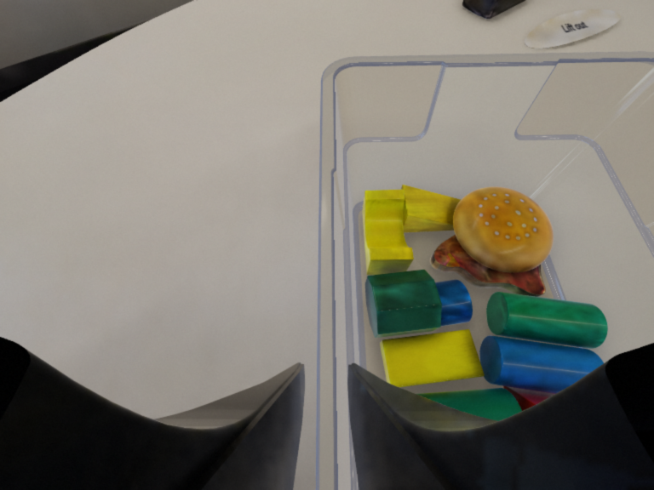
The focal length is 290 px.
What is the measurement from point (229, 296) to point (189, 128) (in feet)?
0.636

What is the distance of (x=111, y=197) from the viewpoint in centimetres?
26.7

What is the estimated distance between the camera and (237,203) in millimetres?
262

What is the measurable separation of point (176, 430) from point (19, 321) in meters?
0.296

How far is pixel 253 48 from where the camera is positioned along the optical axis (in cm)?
36.6

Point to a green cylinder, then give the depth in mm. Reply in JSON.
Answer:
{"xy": [518, 315], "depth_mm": 182}

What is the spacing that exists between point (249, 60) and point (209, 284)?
0.286m

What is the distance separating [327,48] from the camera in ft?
1.190

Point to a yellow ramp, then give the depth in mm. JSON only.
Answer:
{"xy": [415, 207], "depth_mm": 223}

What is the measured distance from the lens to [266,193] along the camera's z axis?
0.266 meters

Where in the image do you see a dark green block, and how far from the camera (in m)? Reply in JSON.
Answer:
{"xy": [393, 316], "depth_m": 0.175}

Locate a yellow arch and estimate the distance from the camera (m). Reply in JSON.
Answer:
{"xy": [381, 214], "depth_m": 0.227}

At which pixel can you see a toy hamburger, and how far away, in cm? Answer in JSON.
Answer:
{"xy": [511, 241], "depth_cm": 20.2}

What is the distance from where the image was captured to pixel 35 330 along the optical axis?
21.5cm

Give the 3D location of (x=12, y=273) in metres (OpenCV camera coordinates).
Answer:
(-0.255, 0.023, 0.236)

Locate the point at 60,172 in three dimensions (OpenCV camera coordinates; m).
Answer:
(-0.259, -0.071, 0.282)

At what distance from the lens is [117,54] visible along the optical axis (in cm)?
36.6

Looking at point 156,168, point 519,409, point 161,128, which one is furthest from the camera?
point 161,128

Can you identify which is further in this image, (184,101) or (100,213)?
(184,101)

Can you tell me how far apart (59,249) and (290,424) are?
0.279 metres

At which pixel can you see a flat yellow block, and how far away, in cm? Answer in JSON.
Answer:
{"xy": [446, 364], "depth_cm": 18.4}

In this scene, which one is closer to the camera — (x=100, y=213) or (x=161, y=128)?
(x=100, y=213)

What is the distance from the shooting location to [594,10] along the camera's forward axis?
386mm
